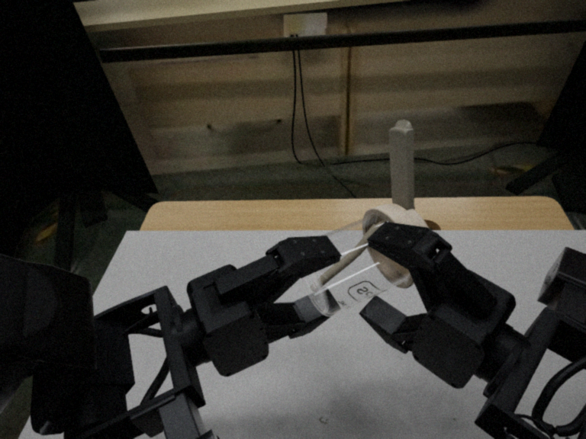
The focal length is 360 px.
Q1. How much distance separates the camera from the spot at (17, 322) (inches)? A rough figure will do. Write numbers in words.
A1. Eight inches.

Q2. Along the viewing direction, how far away is the spot at (333, 373) (inches)? A rough figure will do. Write numbers in words.
A2. Eighteen inches.

Q3. What's the straight distance from the spot at (17, 322) over to the spot at (178, 259) (inches)? A rough figure will do. Write numbers in words.
A3. Sixteen inches.

Q4. I want to know how far the spot at (68, 297) is from the camera. I need it in inches. A rough figure will do. Write numbers in words.
A4. Ten inches.

Q5. What is the Euclidean distance between the spot at (488, 202) and the spot at (333, 373) (inches)? A rough figure will do. Write numbers in words.
A5. Eighteen inches.

Q6. The spot at (488, 202) closer than 48 inches to the lens? True or false?
A6. True.

Q7. Roughly how much farther back than the spot at (20, 366) is the spot at (119, 177) (inches)? A rough figure will do. Write numbers in words.
A7. Fifty inches.

